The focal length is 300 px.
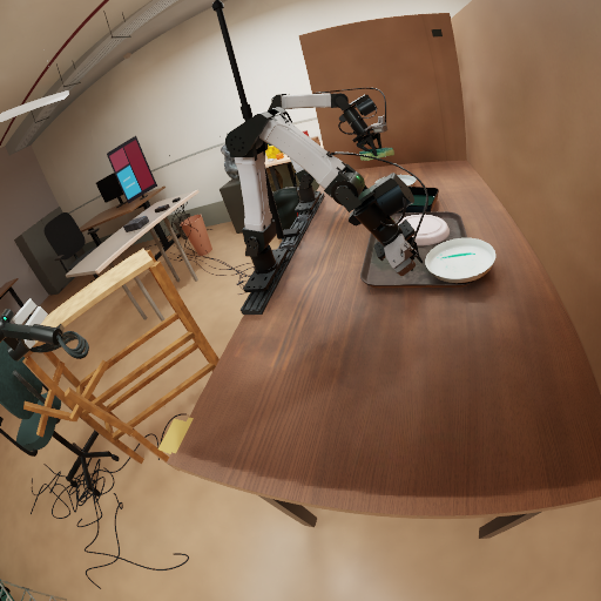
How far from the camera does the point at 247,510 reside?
1.046m

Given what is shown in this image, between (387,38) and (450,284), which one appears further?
(387,38)

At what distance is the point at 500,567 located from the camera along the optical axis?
59.1cm

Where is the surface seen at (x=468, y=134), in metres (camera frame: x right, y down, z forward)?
(0.843, -0.832, 1.207)

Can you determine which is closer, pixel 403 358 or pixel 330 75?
pixel 403 358

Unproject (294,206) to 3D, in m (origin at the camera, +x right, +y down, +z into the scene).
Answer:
(-0.054, -0.794, 2.479)

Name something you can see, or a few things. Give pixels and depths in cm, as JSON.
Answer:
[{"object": "white plate", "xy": [440, 264], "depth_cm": 72.2}]

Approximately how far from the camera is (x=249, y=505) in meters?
1.062

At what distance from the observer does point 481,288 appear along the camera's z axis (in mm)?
630

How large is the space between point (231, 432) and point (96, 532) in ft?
4.599

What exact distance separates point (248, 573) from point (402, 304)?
1126 millimetres

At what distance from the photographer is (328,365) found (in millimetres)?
590

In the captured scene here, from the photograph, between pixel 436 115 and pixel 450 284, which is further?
pixel 436 115

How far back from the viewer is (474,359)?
0.496 meters

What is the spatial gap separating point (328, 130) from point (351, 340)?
51.87 inches

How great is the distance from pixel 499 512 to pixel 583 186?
58.4cm

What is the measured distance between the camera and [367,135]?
38.53 inches

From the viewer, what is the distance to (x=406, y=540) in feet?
2.638
